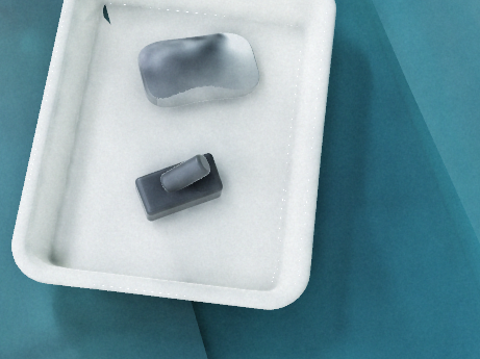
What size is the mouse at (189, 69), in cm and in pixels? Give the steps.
Physical size ≈ 9.8 cm
Edge pixels: (140, 77), (256, 60)
Size in pixels = √((256 − 140)² + (77 − 60)²) = 117 px
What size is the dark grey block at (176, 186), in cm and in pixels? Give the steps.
Physical size ≈ 6.6 cm
Edge pixels: (139, 200), (218, 172)
Size in pixels = √((218 − 139)² + (200 − 172)²) = 84 px
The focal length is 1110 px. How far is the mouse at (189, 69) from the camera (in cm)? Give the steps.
Depth = focal length × physical size / size in pixels = 1110 × 9.8 / 117 = 93.0 cm
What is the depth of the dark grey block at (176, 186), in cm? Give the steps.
Depth = focal length × physical size / size in pixels = 1110 × 6.6 / 84 = 87.2 cm
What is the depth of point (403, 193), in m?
0.91
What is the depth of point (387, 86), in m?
0.95
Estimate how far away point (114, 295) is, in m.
0.85
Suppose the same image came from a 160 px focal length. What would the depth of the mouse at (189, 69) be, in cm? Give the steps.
Depth = focal length × physical size / size in pixels = 160 × 9.8 / 117 = 13.4 cm
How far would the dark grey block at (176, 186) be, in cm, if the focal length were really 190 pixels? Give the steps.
Depth = focal length × physical size / size in pixels = 190 × 6.6 / 84 = 14.9 cm
